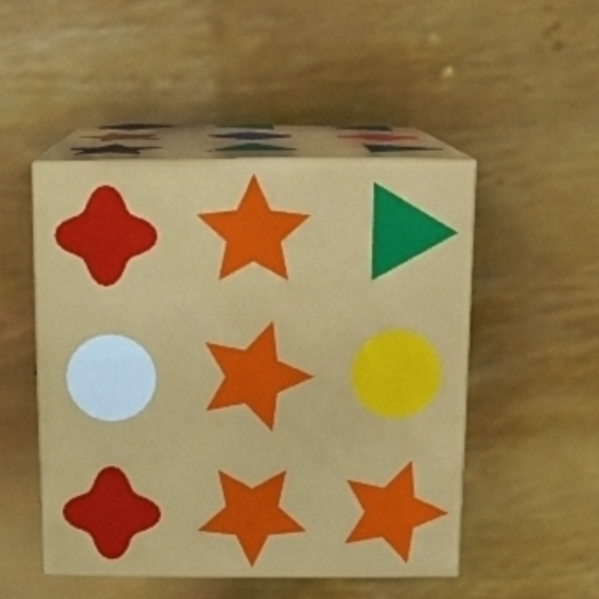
Distance of the multicolour puzzle cube seen at column 173, row 400 from the lens in m?
About 0.176 meters.
With pixel column 226, row 479 as zero, what's the depth of pixel column 0, row 337 in m?
About 0.053 meters.
How far from the camera would you say pixel column 365, row 566 is in m?
About 0.182 meters.
Let me know whether pixel column 86, row 454 is farther from the camera than 0.07 meters. Write 1 for yes and 0 for no.
1
Estimate the true distance between pixel column 226, row 479 and the multicolour puzzle cube seen at column 173, row 400. [m]
About 0.013 meters.
Quick one: depth of pixel column 55, row 379 in m?
About 0.174 meters.
What's the 3D distance pixel column 322, row 184 to pixel column 135, row 20 in m?
About 0.066 meters.
